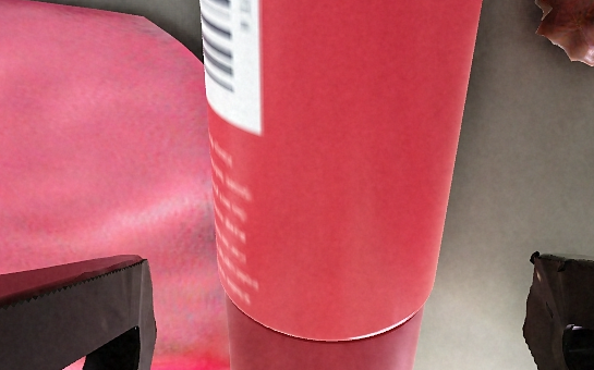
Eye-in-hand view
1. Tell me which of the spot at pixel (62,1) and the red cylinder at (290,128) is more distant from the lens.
The spot at pixel (62,1) is farther.
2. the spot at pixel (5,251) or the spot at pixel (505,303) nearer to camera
Pretty sure it's the spot at pixel (5,251).
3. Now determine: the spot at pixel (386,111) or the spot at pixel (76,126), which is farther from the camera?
the spot at pixel (76,126)
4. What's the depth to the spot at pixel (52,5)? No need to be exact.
The depth is 9cm.
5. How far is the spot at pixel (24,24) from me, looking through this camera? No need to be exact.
9cm or so.
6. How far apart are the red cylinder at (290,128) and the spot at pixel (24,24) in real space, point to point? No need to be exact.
Estimated: 5cm.
